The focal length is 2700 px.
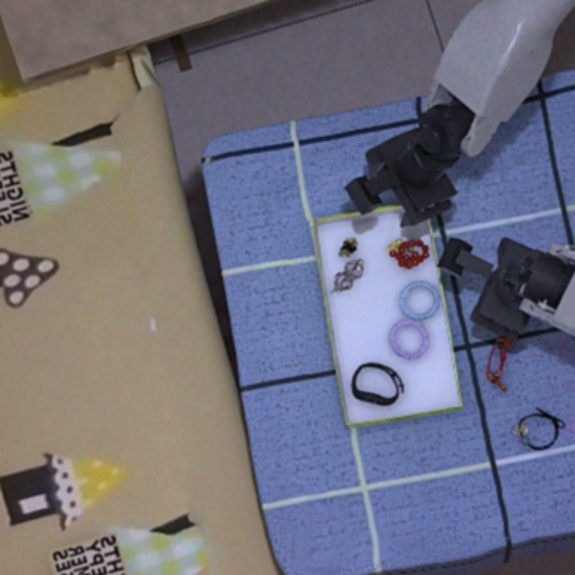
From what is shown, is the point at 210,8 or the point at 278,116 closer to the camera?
the point at 210,8

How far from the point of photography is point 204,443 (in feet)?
11.97

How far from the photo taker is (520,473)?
3558 millimetres

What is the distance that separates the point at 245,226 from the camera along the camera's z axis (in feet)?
11.96

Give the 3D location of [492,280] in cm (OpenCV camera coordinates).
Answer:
(26.1, -0.9, 344.3)

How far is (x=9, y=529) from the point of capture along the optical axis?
11.943 feet

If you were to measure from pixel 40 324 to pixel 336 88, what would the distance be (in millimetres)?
729

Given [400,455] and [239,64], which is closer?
[400,455]

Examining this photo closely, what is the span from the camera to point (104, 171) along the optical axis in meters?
3.74

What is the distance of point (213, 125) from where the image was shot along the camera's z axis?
13.709ft

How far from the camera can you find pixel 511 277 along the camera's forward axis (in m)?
3.34

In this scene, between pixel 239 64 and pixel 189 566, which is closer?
pixel 189 566

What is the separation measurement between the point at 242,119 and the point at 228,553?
0.84m

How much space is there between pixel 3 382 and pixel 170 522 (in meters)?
0.30

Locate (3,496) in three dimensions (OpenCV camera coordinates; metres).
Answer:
(-0.383, 0.283, 3.651)

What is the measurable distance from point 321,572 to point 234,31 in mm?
1029

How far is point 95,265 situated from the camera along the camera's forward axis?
3.71 metres
